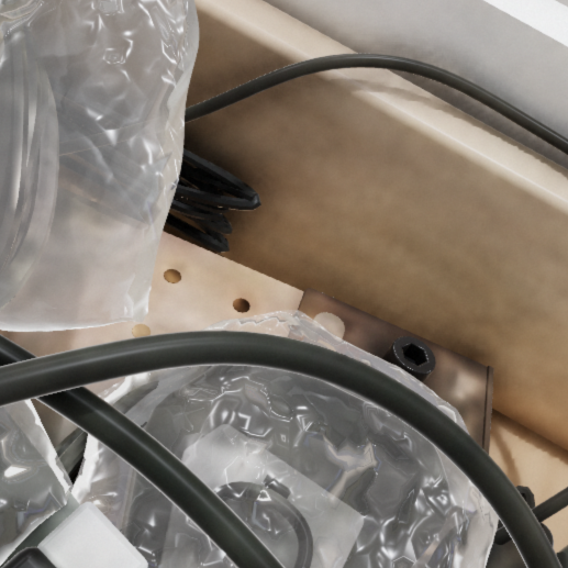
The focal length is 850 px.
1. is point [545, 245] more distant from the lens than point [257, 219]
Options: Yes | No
No
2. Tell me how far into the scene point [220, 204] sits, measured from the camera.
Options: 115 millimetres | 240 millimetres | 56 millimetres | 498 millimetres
240 millimetres
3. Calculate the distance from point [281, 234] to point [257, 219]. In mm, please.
9 millimetres
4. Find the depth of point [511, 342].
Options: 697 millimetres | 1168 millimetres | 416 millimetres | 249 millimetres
249 millimetres
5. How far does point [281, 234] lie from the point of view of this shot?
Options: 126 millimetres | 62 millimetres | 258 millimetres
258 millimetres
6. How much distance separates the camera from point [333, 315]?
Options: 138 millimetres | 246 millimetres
246 millimetres
